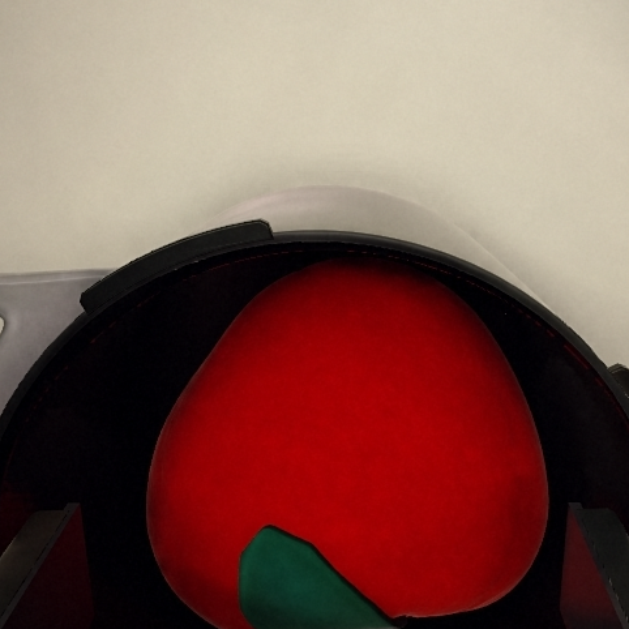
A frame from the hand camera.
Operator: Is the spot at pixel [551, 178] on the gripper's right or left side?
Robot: right
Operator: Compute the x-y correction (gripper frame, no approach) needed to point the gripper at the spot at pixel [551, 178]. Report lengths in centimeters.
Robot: 5.1cm right, then 5.0cm up
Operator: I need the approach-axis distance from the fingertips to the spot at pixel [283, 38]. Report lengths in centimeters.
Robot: 8.2cm
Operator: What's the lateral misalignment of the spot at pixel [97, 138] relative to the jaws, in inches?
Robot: 2.5in left
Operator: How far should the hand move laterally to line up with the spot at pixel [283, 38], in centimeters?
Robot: 1.4cm left
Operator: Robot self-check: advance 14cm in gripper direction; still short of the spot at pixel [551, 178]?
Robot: no
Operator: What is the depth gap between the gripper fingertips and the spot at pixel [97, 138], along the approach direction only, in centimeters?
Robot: 8.7cm
